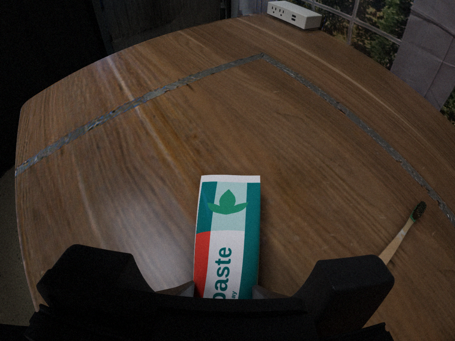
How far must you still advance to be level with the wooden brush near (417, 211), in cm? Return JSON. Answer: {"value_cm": 5.4}
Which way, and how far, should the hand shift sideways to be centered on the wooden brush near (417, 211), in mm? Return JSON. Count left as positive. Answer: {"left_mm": -217}
